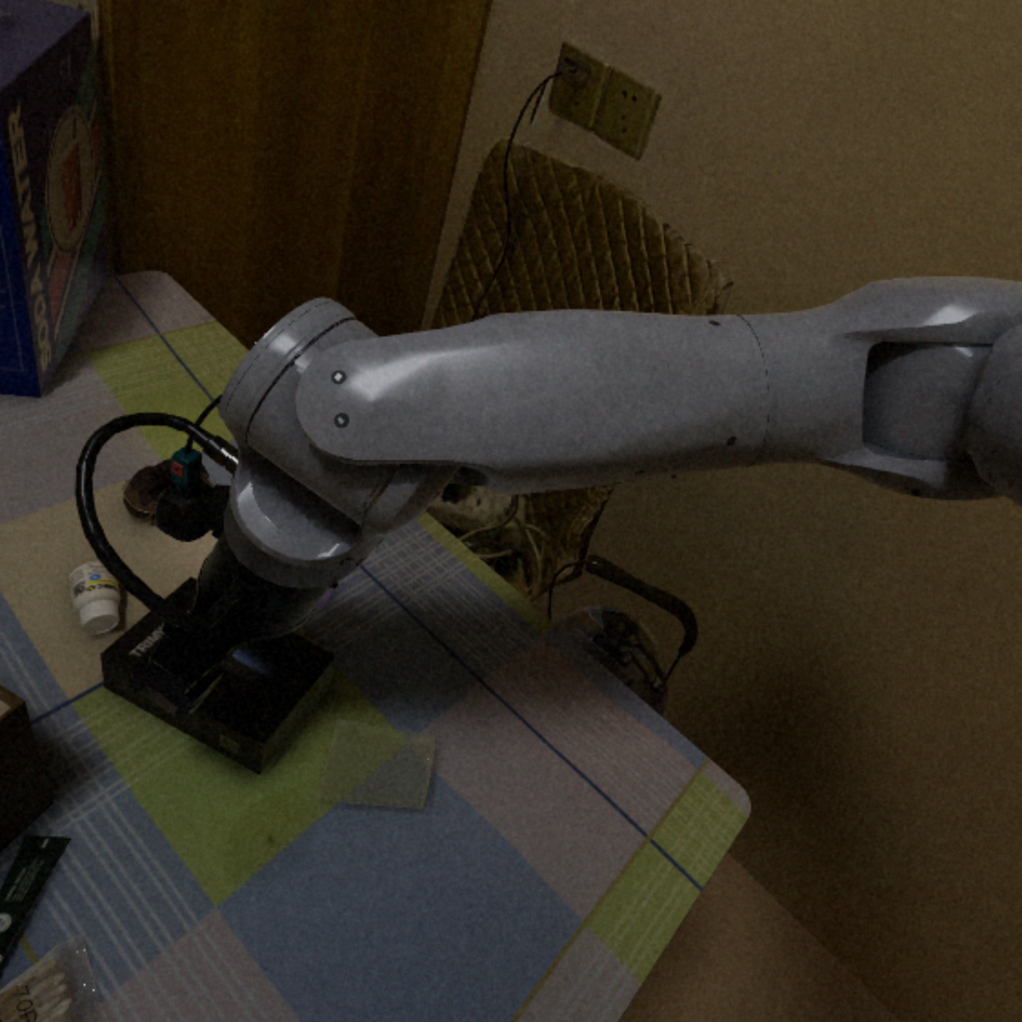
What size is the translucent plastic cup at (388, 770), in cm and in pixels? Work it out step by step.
True size ≈ 7.0 cm
Edge pixels: (325, 758), (428, 778)
Size in pixels = √((428 − 325)² + (778 − 758)²) = 105 px
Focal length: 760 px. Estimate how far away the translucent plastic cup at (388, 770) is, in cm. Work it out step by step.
Depth = focal length × true size ÷ size in pixels = 760 × 7.0 ÷ 105 = 50.7 cm
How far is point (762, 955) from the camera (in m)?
1.231
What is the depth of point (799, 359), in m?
0.378
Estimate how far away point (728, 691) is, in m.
1.217
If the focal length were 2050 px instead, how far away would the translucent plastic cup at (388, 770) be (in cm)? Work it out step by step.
Depth = focal length × true size ÷ size in pixels = 2050 × 7.0 ÷ 105 = 136.7 cm
